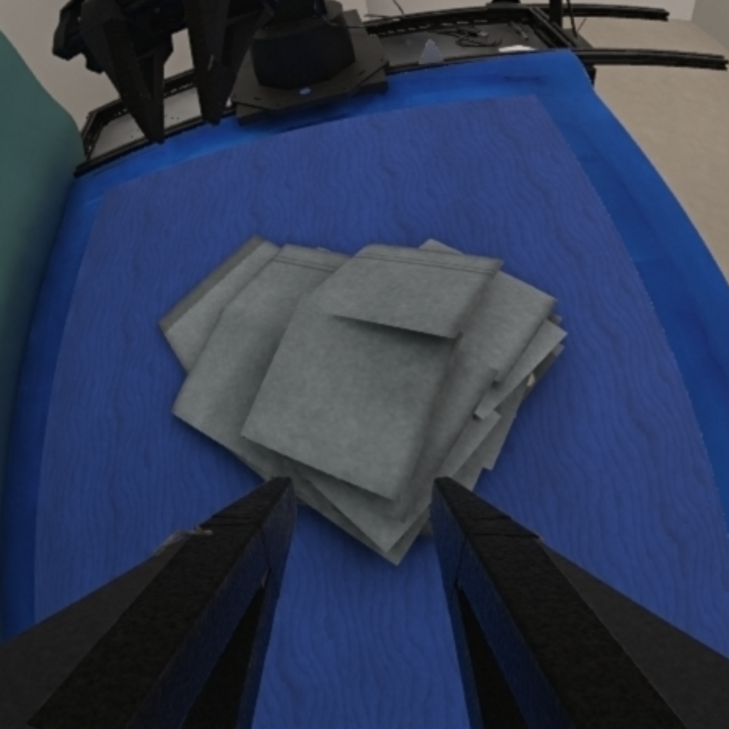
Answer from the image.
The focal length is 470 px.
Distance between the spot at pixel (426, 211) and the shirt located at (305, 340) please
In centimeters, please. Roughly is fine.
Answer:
15
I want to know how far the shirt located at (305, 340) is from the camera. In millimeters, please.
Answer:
229
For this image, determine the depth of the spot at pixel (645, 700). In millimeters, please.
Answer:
32
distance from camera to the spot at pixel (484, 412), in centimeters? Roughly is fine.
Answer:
20
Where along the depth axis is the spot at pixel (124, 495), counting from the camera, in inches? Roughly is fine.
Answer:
10
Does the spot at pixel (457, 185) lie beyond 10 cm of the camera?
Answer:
yes
